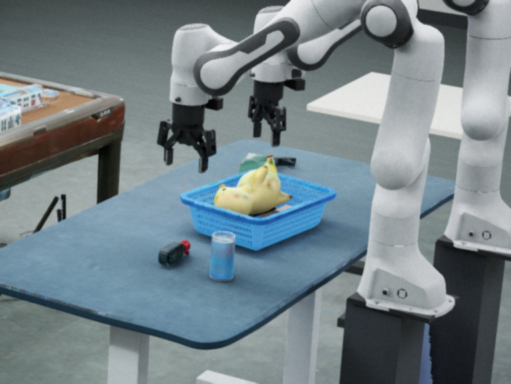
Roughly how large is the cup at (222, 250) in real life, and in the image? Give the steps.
True span ≈ 11.6 cm
Edges: (221, 281), (224, 231)
Span in the image = √((224 - 221)² + (281 - 231)²) = 50 px
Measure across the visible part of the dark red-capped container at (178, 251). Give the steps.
True span ≈ 4.7 cm
Edges: (166, 245), (176, 261)
Span in the image = √((176 - 166)² + (261 - 245)²) = 19 px
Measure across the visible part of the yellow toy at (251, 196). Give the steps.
True span ≈ 10.2 cm
Edges: (242, 176), (259, 213)
Span in the image = √((259 - 242)² + (213 - 176)²) = 41 px
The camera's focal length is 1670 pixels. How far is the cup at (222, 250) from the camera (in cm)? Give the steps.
Distance = focal length · true span / span in the image = 1670 · 11.6 / 50 = 387.4 cm
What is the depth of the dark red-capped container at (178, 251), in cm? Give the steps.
Distance = focal length · true span / span in the image = 1670 · 4.7 / 19 = 413.1 cm
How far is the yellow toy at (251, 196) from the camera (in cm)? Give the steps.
Distance = focal length · true span / span in the image = 1670 · 10.2 / 41 = 415.5 cm
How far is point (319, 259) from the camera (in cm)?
404.0
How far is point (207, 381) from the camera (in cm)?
499.3
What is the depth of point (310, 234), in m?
4.206
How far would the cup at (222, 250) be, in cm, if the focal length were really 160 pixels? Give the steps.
Distance = focal length · true span / span in the image = 160 · 11.6 / 50 = 37.1 cm
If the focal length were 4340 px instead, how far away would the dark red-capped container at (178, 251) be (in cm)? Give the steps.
Distance = focal length · true span / span in the image = 4340 · 4.7 / 19 = 1073.6 cm
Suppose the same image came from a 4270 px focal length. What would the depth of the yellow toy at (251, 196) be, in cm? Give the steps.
Distance = focal length · true span / span in the image = 4270 · 10.2 / 41 = 1062.3 cm
